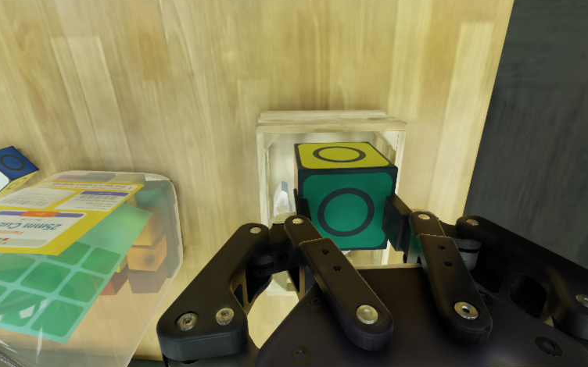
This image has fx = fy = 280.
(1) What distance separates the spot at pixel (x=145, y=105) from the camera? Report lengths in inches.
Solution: 9.6
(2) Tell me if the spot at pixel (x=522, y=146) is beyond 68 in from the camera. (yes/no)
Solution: No.
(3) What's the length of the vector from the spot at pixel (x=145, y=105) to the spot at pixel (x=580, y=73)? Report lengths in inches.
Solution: 52.4
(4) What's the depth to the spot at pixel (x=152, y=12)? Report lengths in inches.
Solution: 8.6
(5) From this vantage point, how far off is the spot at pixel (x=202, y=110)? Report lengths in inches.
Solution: 9.8
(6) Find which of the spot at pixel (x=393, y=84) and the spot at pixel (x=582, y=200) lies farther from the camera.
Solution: spot at pixel (x=582, y=200)
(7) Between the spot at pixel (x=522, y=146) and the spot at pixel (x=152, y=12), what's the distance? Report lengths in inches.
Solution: 49.5
